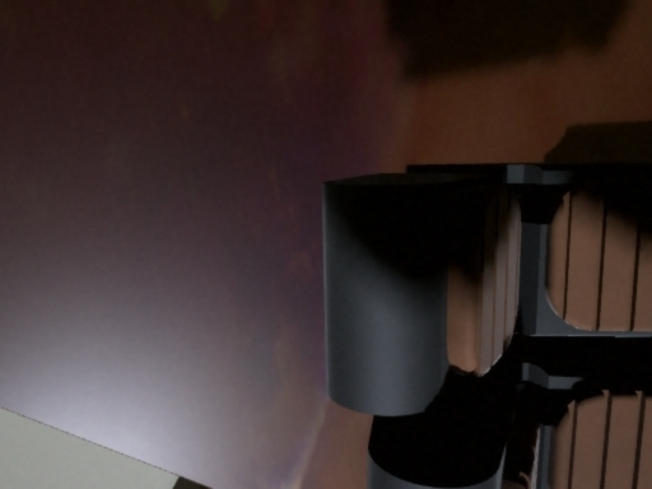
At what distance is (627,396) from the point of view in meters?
0.06

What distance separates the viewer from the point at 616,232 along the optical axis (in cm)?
6.1

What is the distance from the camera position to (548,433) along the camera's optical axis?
6.5 centimetres

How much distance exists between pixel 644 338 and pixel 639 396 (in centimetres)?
1.7

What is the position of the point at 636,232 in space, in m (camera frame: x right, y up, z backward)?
(0.035, 0.001, -0.061)

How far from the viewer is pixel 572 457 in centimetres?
6.3

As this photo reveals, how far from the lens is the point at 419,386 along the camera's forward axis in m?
0.05

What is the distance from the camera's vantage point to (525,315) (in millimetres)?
67

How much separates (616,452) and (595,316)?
0.02 m

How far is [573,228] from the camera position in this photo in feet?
0.20

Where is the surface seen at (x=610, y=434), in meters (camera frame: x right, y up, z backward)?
(0.033, -0.022, -0.063)

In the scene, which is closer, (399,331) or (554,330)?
(399,331)

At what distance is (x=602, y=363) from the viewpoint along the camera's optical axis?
0.219ft

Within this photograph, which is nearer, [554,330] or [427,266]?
[427,266]

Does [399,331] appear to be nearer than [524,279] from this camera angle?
Yes

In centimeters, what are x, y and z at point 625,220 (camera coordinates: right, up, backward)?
(3.3, 0.3, -6.0)

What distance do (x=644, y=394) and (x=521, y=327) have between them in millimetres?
15

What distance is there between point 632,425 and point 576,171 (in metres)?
0.03

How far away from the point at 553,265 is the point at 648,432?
2.2cm

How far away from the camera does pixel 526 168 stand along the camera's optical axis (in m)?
0.07
